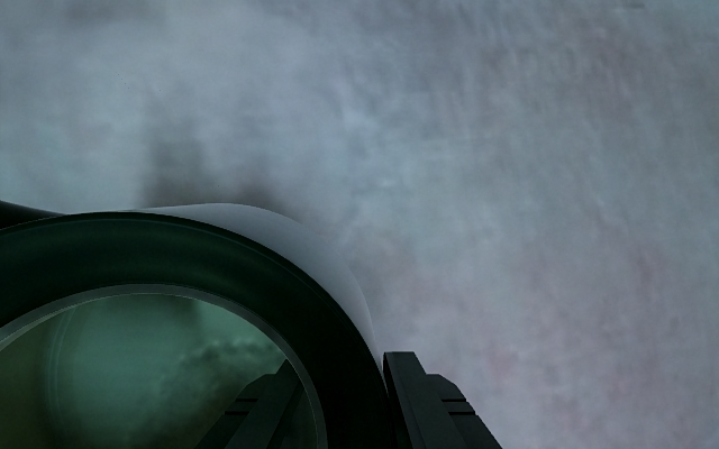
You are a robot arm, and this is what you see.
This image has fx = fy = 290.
the depth at the spot at pixel (x=179, y=400)? [metres] Tell me briefly.
It's roughly 0.087 metres from the lens.
What's the range from the camera to the spot at pixel (x=160, y=347)? [metres] Tell me briefly.
About 0.087 metres from the camera.
How far is the spot at pixel (x=36, y=332) from where the picture was taken? [metres] Tell me briefly.
Roughly 0.076 metres.
The spot at pixel (x=37, y=410) and the spot at pixel (x=82, y=342): distance? [metres] Tell me briefly.
About 0.018 metres.
